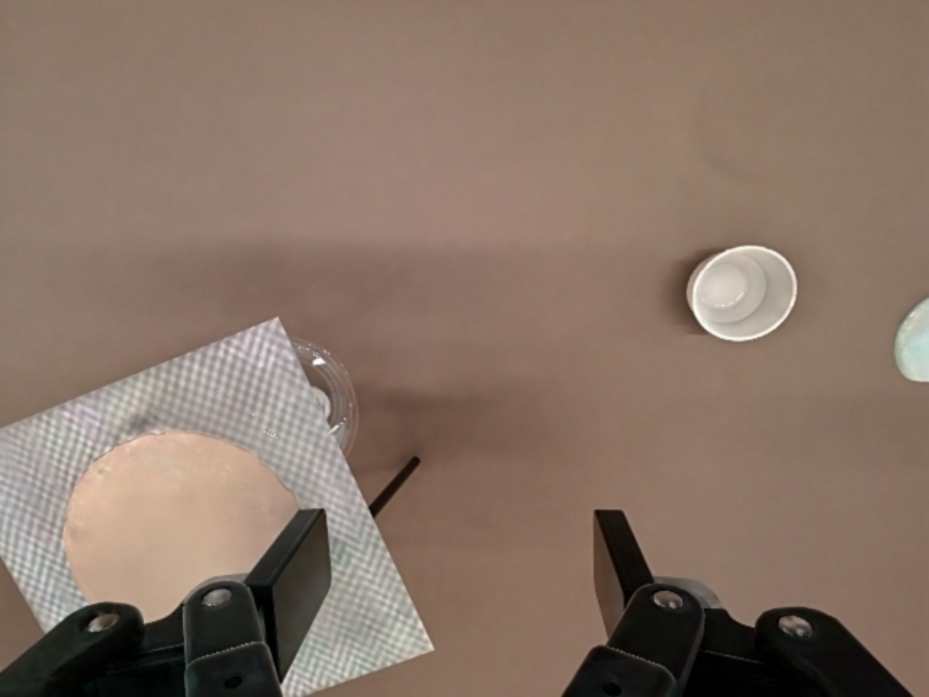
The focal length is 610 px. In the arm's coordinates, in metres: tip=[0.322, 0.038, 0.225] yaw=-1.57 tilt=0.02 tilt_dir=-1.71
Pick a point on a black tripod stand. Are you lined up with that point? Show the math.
Black tripod stand: pixel (379, 503)
Going straight down, the gripper lands at: (474, 381)
Offset right in the picture ≈ -0.041 m
Offset up in the picture ≈ -0.039 m
Picture right, in the arm's axes = (cos(yaw), sin(yaw)) = (cos(-1.57), sin(-1.57)) = (0.001, -1.000)
Picture up, in the arm's axes = (-sin(yaw), cos(yaw)) = (1.000, 0.001)
Move = offset right * picture right + offset up * picture up = -0.041 * (0.001, -1.000) + (-0.039) * (1.000, 0.001) = (-0.039, 0.041) m
New position = tip + move = (0.322, 0.038) + (-0.039, 0.041) = (0.283, 0.079) m
Length of the move = sqrt((-0.039)^2 + 0.041^2) = 0.057 m
Lined up (within 0.02 m)? 0.057 >= 0.02, so no
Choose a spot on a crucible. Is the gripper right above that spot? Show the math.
Crucible: pixel (722, 301)
Going straight down, the gripper lands at: (474, 381)
Offset right in the picture ≈ 0.121 m
Offset up in the picture ≈ 0.039 m
Picture right, in the arm's axes = (cos(yaw), sin(yaw)) = (cos(-1.57), sin(-1.57)) = (0.001, -1.000)
Picture up, in the arm's axes = (-sin(yaw), cos(yaw)) = (1.000, 0.001)
Move = offset right * picture right + offset up * picture up = 0.121 * (0.001, -1.000) + 0.039 * (1.000, 0.001) = (0.039, -0.121) m
New position = tip + move = (0.322, 0.038) + (0.039, -0.121) = (0.361, -0.083) m
Length of the move = sqrt(0.039^2 + (-0.121)^2) = 0.127 m
Lined up (within 0.02 m)? 0.127 >= 0.02, so no
